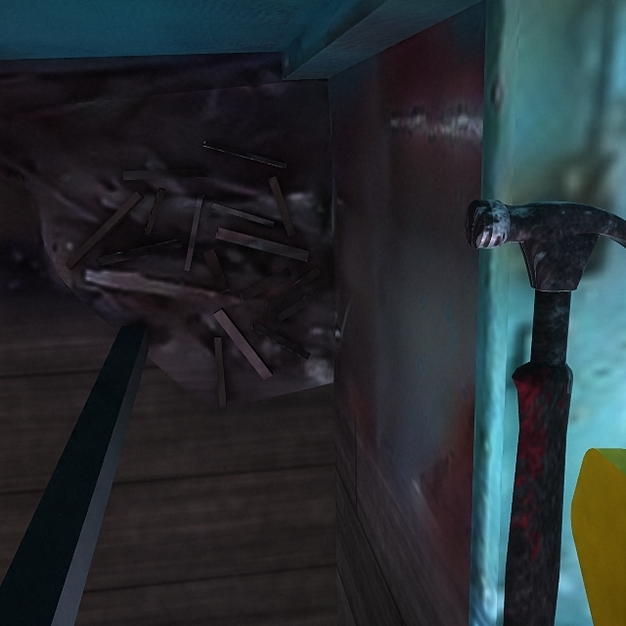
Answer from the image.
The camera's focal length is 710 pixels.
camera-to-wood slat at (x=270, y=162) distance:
114 centimetres.
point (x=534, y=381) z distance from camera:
43 centimetres.
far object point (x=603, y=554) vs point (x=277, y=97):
Point (x=277, y=97).
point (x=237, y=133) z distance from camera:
113 centimetres.
